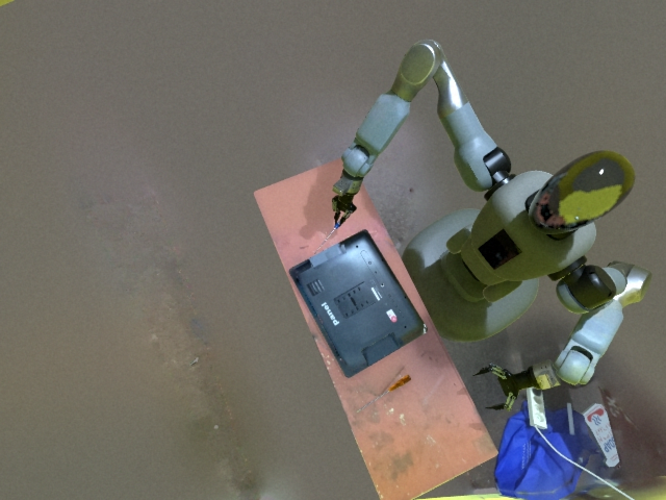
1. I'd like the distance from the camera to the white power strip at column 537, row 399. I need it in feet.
approximately 6.1 ft
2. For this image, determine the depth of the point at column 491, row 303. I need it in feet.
approximately 5.8 ft
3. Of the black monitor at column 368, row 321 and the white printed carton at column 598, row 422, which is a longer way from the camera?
the white printed carton
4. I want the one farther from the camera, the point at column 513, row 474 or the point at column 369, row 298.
the point at column 513, row 474
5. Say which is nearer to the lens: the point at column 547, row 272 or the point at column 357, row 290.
the point at column 547, row 272
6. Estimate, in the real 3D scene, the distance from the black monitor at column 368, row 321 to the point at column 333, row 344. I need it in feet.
approximately 0.5 ft
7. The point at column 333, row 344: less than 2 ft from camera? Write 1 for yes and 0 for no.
0
